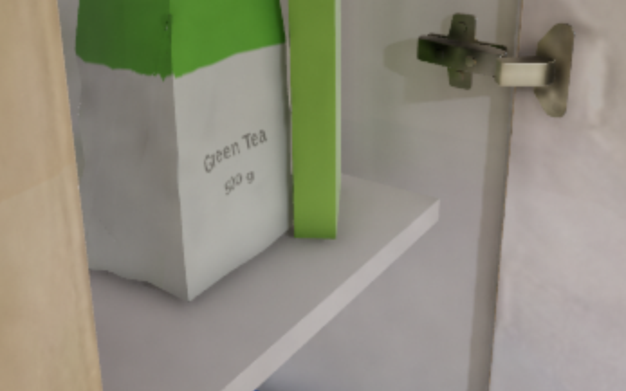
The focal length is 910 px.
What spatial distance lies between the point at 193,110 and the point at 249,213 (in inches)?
3.41

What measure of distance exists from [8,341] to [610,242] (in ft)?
1.45

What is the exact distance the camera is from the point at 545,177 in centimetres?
59.4

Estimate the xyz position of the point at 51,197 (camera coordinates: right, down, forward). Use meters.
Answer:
(-0.068, 0.000, 0.239)

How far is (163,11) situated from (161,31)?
0.01 metres

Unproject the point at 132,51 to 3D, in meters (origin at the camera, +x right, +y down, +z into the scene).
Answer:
(-0.099, -0.079, 0.499)

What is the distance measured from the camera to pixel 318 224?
60.0 centimetres

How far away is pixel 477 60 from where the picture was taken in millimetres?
577

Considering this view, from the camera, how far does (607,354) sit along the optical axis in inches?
24.40

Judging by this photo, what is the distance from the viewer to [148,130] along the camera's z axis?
0.51 metres

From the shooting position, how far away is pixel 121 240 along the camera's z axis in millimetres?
553

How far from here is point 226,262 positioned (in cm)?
56.1

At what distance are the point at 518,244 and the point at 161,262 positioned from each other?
24.6cm

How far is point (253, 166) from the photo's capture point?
1.840 feet

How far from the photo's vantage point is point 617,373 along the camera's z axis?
0.62 m

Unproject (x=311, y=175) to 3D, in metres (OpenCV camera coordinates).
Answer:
(-0.001, -0.013, 0.585)
